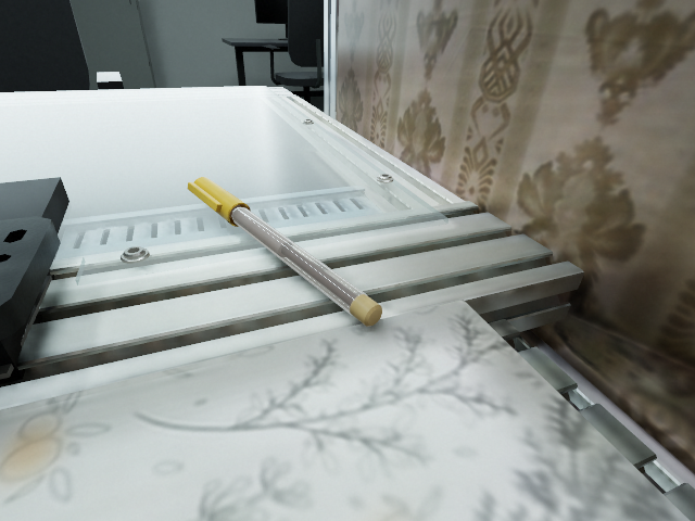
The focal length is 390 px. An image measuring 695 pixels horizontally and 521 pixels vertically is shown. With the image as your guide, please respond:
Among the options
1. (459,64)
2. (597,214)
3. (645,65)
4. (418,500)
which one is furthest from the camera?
(459,64)

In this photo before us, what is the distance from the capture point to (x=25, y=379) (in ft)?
0.43

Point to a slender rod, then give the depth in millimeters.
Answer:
(357, 306), 142 millimeters

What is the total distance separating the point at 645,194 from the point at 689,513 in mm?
109

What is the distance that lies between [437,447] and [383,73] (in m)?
0.31

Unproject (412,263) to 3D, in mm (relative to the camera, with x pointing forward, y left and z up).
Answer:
(187, -31, -1)

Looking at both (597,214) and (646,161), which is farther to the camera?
(597,214)

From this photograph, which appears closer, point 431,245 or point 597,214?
point 597,214

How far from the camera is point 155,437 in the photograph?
0.10 m

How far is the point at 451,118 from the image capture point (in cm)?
25.9

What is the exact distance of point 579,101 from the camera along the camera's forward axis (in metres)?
0.17

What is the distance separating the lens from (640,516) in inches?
3.61

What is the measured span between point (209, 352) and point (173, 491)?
47mm

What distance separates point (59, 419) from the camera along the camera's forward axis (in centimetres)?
10.8

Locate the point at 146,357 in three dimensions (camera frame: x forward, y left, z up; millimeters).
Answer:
(130, 67, -33)

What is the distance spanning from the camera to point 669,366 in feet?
0.51

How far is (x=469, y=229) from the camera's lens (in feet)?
0.72

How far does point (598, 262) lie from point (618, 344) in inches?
1.47
